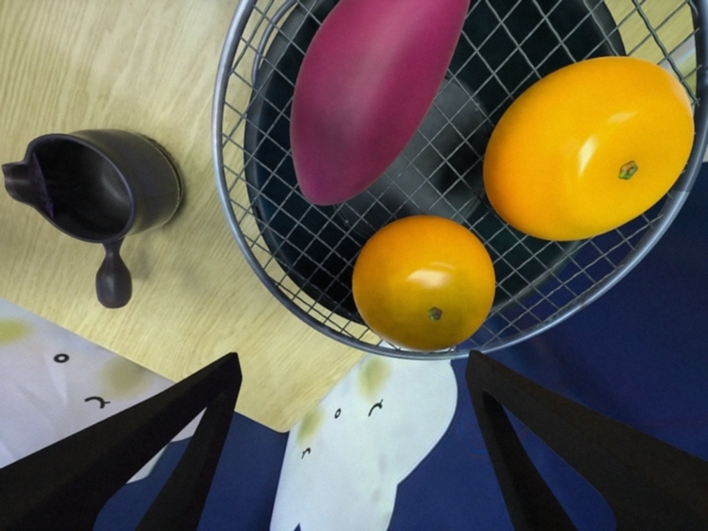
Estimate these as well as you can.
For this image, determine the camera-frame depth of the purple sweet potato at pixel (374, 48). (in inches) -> 3.8
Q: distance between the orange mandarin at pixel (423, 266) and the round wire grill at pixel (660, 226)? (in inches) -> 6.2
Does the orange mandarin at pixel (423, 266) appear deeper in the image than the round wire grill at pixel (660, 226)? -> Nope.
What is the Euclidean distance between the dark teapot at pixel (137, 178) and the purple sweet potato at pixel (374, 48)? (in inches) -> 10.6
